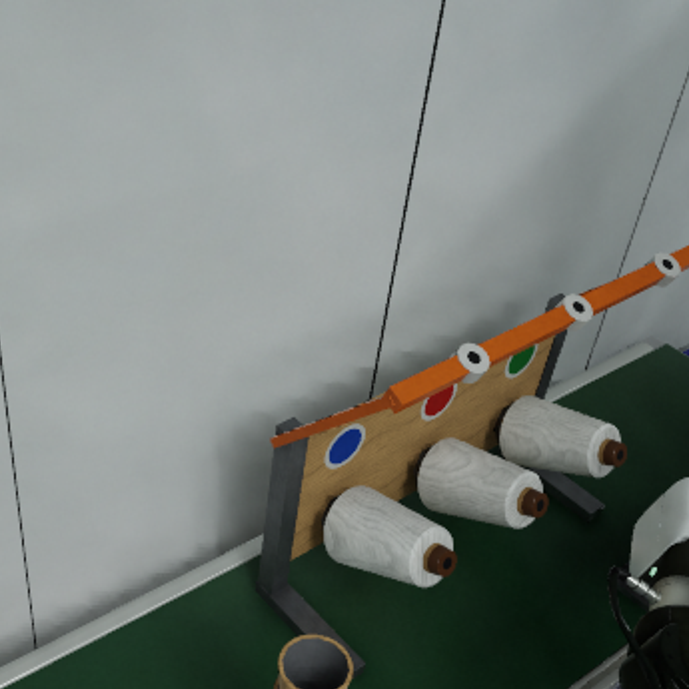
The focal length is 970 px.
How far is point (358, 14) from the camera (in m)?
0.781
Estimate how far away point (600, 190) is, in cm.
111.3
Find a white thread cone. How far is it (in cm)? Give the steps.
Pixel: (408, 546)
Edges: (327, 516), (457, 559)
Size in pixels = sqrt((457 - 327)**2 + (559 - 516)**2) = 137 px
Physical size ~ 12.7 cm
Depth = focal length * physical size / size in pixels = 970 * 12.7 / 137 = 89.9 cm
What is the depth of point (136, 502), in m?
0.984
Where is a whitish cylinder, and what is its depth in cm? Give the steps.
Pixel: (568, 436)
Edges: (501, 421), (620, 465)
Size in pixels = sqrt((620 - 501)**2 + (465 - 421)**2) = 127 px
Physical size ~ 12.9 cm
Depth = focal length * physical size / size in pixels = 970 * 12.9 / 127 = 98.5 cm
